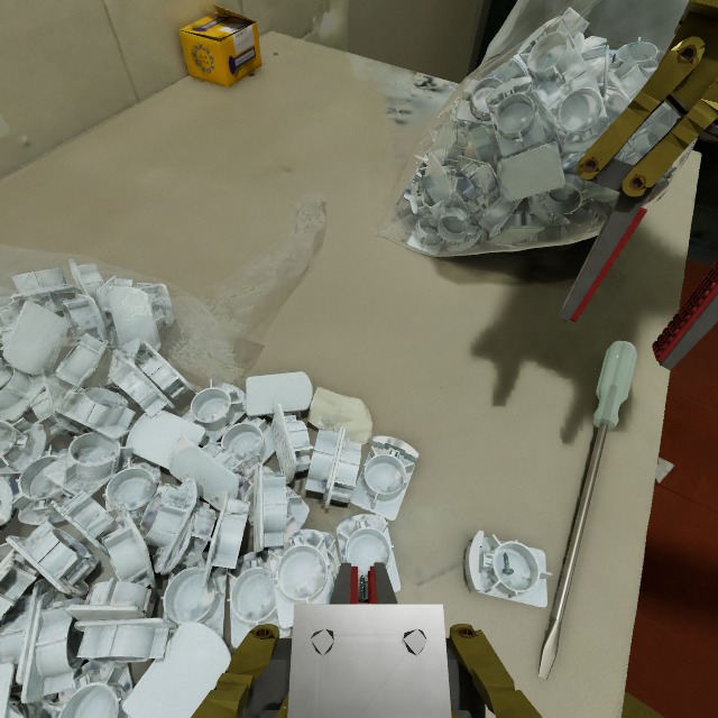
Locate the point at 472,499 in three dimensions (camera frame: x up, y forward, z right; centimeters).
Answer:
(-8.5, 26.2, 6.9)

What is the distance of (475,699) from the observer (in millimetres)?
128

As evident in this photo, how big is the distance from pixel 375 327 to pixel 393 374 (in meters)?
0.045

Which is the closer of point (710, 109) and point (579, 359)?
point (710, 109)

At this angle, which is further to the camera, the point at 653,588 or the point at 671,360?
the point at 653,588

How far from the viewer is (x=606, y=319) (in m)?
0.351

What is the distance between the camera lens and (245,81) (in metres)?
0.557

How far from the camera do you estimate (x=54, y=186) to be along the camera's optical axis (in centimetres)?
41.5

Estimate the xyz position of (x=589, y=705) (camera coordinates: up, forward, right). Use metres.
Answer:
(-0.166, 0.208, 0.111)

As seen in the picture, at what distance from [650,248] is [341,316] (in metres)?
0.301

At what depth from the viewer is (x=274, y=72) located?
57.6cm

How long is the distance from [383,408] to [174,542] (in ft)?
0.479

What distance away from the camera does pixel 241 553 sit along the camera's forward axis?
0.239 metres

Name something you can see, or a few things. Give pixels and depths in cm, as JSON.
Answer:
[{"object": "screwdriver", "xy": [606, 413], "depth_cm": 28.3}, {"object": "yellow box", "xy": [233, 36], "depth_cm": 51.7}]

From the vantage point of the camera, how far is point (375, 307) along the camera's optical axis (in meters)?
0.346

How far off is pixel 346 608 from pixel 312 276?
0.309 metres

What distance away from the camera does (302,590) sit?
8.44 inches

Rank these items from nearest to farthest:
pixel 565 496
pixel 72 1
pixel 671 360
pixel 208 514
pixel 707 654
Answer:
pixel 671 360 < pixel 208 514 < pixel 565 496 < pixel 72 1 < pixel 707 654
